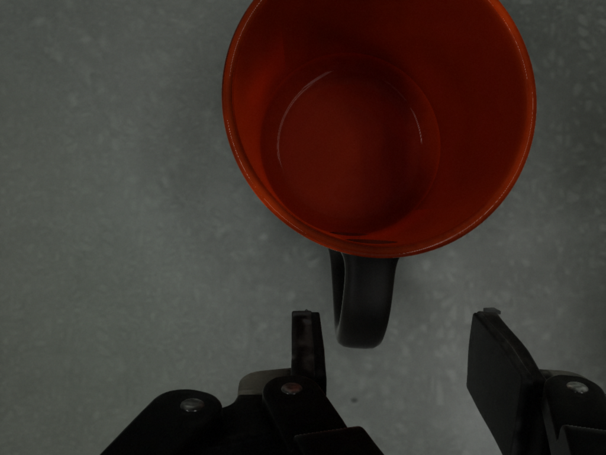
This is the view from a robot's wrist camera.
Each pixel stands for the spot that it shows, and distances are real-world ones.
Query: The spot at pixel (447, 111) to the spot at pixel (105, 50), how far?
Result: 14.0cm or so.
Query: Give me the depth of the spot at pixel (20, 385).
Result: It's 23.9cm away.
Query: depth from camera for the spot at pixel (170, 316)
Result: I'd estimate 24.3cm.
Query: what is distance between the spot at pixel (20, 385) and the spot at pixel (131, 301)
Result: roughly 5.4cm
